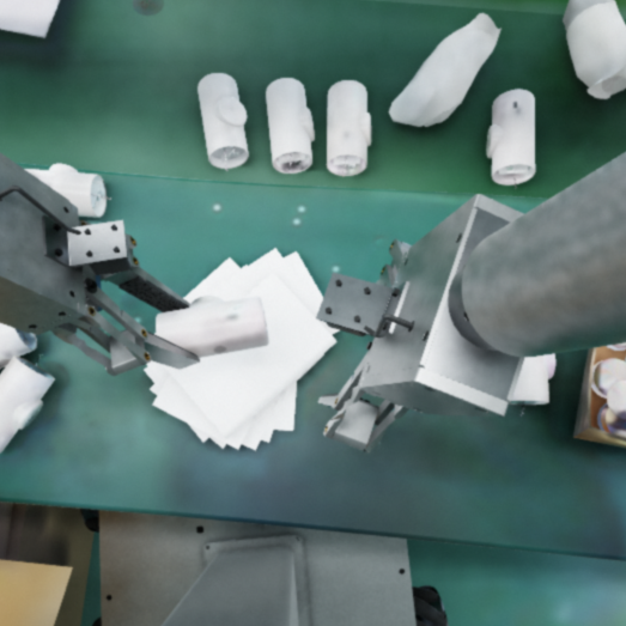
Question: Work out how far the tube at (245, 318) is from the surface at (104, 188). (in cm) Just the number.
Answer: 27.6

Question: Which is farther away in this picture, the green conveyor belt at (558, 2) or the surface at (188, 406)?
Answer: green conveyor belt at (558, 2)

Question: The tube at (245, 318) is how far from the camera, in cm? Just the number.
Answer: 44.1

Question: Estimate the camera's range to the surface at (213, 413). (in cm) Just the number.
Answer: 51.7

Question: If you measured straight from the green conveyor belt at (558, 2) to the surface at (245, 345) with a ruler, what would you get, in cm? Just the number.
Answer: 60.0

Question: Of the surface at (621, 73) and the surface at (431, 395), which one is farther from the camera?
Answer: surface at (621, 73)

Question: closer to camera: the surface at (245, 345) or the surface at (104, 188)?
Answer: surface at (245, 345)

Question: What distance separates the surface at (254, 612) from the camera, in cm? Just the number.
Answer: 52.2

